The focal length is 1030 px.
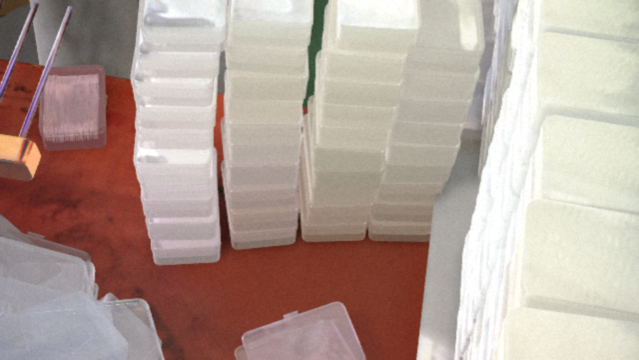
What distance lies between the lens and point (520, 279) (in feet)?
1.550

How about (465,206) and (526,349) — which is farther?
(465,206)

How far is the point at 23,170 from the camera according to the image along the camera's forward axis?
0.749 m

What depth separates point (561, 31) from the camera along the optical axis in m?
0.582

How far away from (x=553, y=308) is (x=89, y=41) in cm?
116.0

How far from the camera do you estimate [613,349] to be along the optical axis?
0.446m

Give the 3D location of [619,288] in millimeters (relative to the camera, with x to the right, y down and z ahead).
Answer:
(136, 49, 467)

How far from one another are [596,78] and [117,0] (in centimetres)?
104.2

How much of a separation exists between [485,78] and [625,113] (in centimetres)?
43.7

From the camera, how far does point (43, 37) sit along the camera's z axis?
1531 millimetres

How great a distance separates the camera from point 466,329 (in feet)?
2.385

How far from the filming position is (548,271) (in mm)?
471

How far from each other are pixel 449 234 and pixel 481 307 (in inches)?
7.05

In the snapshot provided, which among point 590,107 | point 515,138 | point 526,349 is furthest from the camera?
point 515,138

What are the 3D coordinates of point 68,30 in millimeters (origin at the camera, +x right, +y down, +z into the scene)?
(-364, -216, 1492)

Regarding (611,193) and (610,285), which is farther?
(611,193)

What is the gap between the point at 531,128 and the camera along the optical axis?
1.845 ft

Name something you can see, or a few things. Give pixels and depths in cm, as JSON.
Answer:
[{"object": "translucent plastic box", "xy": [60, 99], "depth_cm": 95.9}]
